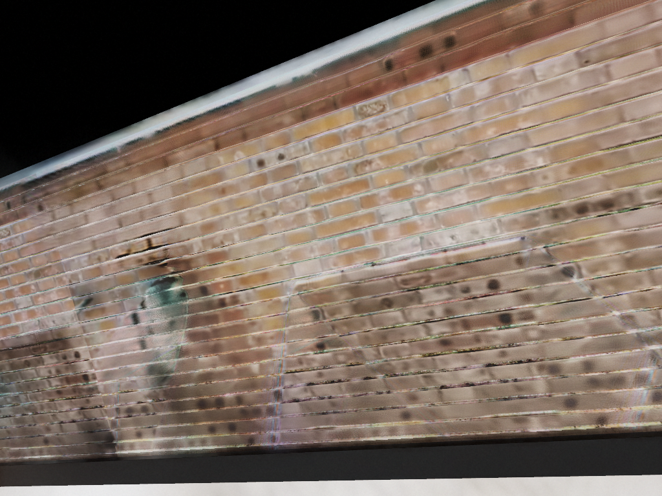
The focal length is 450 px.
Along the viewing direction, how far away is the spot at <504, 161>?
1.39 m
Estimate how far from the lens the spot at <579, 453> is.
1.41 m
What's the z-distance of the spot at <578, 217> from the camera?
1.34 m
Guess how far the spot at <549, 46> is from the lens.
1.30 m
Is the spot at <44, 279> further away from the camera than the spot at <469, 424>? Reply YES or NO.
YES
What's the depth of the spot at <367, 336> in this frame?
1.63 m
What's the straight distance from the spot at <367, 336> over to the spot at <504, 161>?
0.75 m
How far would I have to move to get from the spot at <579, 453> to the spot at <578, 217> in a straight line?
0.73 m
